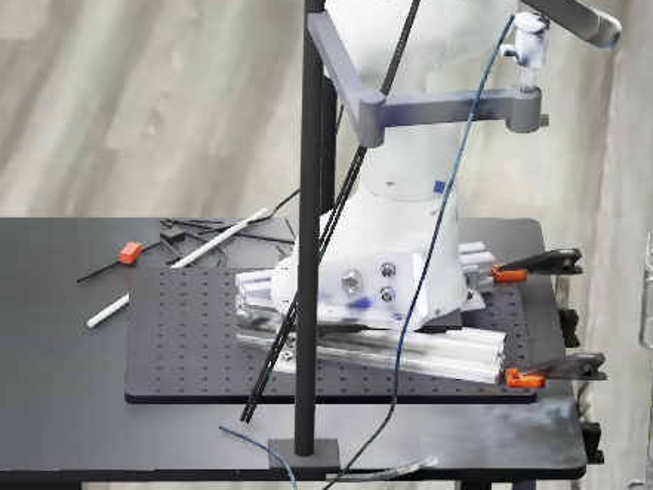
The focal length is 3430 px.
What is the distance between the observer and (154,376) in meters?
3.796

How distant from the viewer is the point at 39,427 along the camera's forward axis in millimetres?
3716

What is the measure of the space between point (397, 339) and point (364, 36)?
36.7cm

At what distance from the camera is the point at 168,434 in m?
3.706

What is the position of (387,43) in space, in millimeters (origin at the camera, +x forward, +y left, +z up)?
(3647, -65, 214)

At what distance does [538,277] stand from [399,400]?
1.162 ft

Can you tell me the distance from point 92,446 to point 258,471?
0.184 m

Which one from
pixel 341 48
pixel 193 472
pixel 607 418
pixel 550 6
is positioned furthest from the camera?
pixel 607 418

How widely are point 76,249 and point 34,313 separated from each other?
0.550ft

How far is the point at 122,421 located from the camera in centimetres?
373.0

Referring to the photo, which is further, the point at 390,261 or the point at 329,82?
the point at 329,82

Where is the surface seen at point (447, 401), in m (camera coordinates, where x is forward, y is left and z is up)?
(3.773, -0.134, -0.173)

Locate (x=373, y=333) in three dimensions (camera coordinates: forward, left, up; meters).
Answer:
(3.803, -0.053, -0.099)

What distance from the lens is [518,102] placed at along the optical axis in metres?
3.191

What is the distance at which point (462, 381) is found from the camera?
149.54 inches

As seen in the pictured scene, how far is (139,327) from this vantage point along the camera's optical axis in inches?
153.44

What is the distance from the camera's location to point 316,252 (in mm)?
3552

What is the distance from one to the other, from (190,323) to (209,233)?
0.254m

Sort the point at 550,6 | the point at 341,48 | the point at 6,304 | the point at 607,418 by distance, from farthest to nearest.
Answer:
the point at 607,418, the point at 6,304, the point at 341,48, the point at 550,6

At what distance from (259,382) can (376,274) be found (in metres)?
0.204

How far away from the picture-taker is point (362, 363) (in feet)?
12.544

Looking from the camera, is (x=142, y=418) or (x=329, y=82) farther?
(x=329, y=82)
